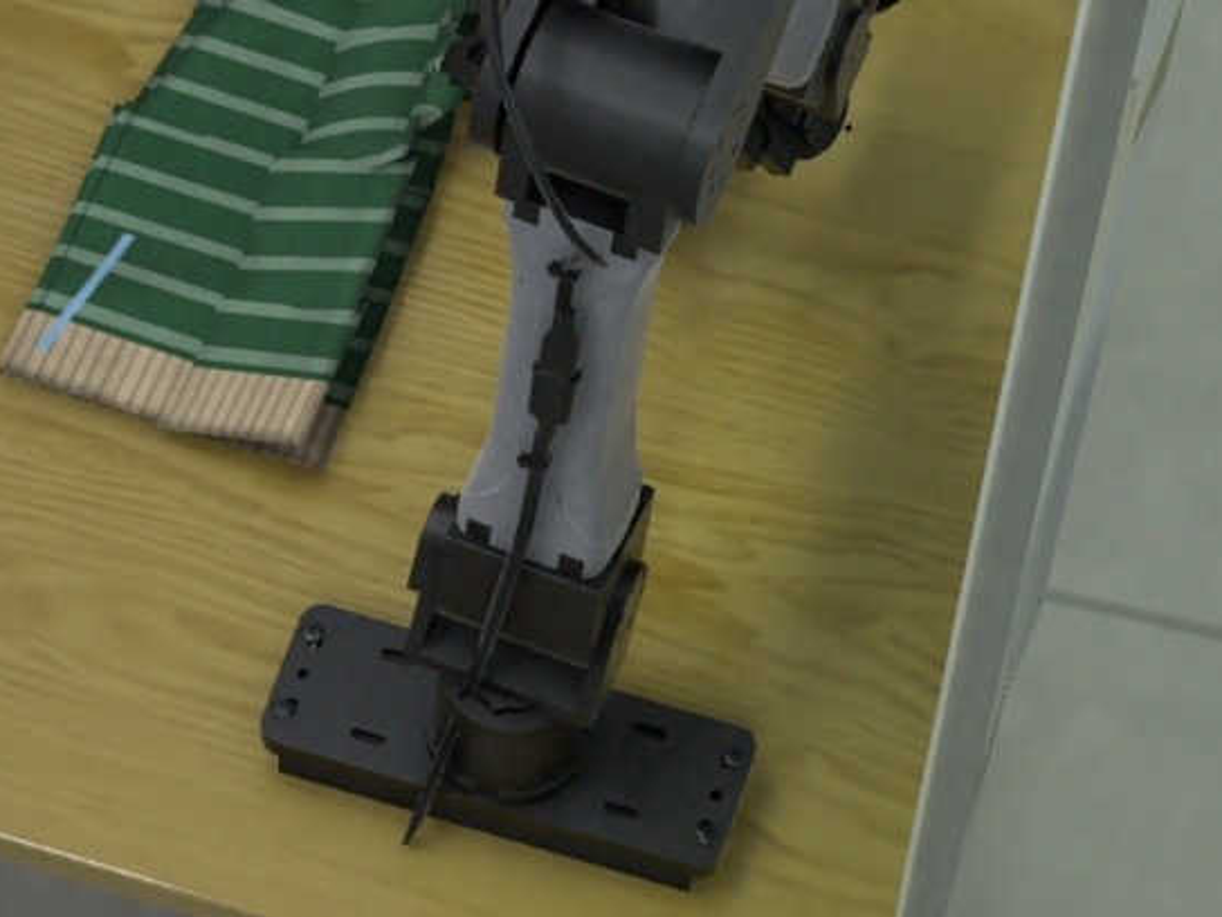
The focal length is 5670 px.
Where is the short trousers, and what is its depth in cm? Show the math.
Pixel: (250, 333)
Opposite edges: (102, 134), (408, 253)
Apparent size = √((408 − 102)² + (253 − 134)²) = 328 px
Real size ≈ 14.8 cm
Distance from the camera = focal length × real size / apparent size = 5670 × 14.8 / 328 = 255.8 cm
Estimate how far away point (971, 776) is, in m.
1.941
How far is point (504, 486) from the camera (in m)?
2.211
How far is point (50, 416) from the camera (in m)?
2.459
